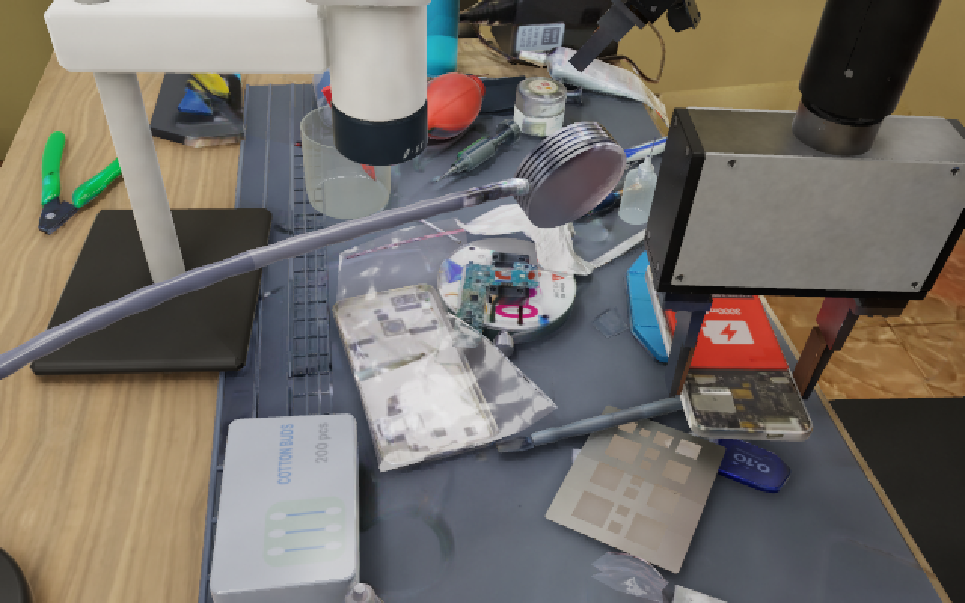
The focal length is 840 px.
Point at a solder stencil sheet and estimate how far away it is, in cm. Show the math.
Position in the image: (656, 457)
Opposite edges: (574, 461), (702, 511)
Span in the image = √((702 − 574)² + (511 − 461)²) = 137 px
Real span ≈ 8.2 cm
Distance = focal length × real span ÷ span in the image = 840 × 8.2 ÷ 137 = 50.3 cm
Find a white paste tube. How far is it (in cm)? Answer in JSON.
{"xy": [594, 77], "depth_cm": 89.4}
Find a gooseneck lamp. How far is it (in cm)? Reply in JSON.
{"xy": [585, 168], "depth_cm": 45.9}
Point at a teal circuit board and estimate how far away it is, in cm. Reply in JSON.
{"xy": [475, 287], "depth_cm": 62.5}
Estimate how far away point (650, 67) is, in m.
2.047
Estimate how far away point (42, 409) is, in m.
0.546
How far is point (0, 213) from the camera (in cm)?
69.5
